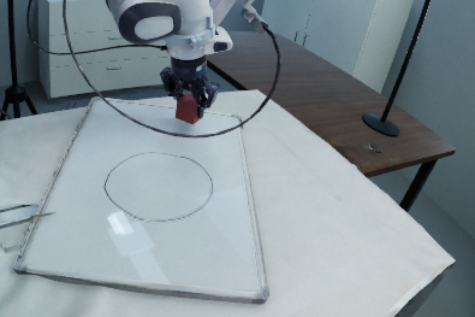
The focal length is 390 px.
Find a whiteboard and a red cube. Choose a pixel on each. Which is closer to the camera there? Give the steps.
Whiteboard: pixel (140, 239), depth ≈ 63.0 cm
Red cube: pixel (184, 104), depth ≈ 86.0 cm
Depths: 63.0 < 86.0
Closer to the camera: whiteboard
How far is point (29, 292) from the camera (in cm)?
52.5
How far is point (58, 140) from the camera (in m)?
0.837
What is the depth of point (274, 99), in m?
1.239
